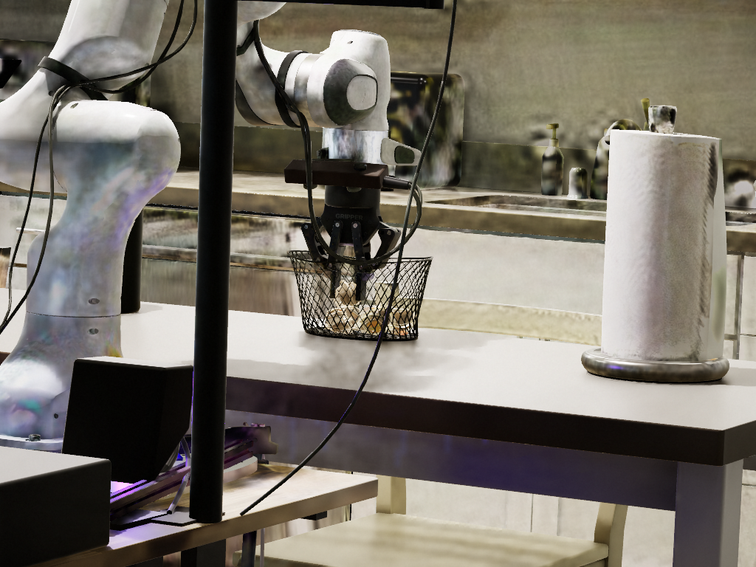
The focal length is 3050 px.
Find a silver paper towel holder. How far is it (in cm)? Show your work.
Position in the image: (620, 366)
Opposite edges: (581, 361), (727, 372)
Span in the image = sqrt((727 - 581)^2 + (372 - 361)^2) = 146 px
Real span ≈ 18.2 cm
Depth = focal length * real span / span in the image = 3050 * 18.2 / 146 = 380.2 cm
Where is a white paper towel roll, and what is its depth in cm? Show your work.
Position in the image: (676, 324)
Opposite edges: (605, 243), (726, 249)
Span in the image = sqrt((726 - 605)^2 + (249 - 243)^2) = 121 px
Real span ≈ 15.2 cm
Depth = focal length * real span / span in the image = 3050 * 15.2 / 121 = 383.1 cm
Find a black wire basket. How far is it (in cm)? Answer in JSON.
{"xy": [324, 334], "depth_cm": 412.3}
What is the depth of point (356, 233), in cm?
408.0
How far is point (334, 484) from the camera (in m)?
3.47
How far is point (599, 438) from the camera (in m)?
3.45
